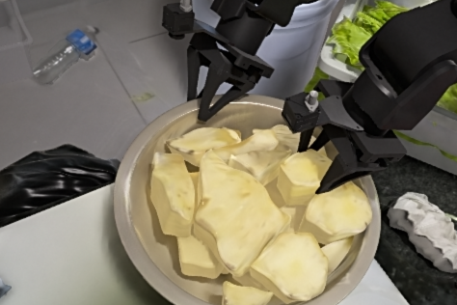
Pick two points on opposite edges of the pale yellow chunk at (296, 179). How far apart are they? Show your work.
Actual size ≈ 7.0 cm
Edge pixels: (284, 201), (314, 150)
Size in pixels = √((314 − 284)² + (201 − 150)²) = 59 px
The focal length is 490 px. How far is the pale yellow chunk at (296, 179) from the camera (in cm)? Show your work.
Depth = focal length × actual size / size in pixels = 490 × 7.0 / 59 = 58.1 cm
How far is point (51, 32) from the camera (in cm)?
210.0
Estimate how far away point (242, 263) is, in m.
0.517
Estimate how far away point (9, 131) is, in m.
1.813
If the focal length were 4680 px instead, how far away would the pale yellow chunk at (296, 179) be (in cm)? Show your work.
Depth = focal length × actual size / size in pixels = 4680 × 7.0 / 59 = 555.3 cm
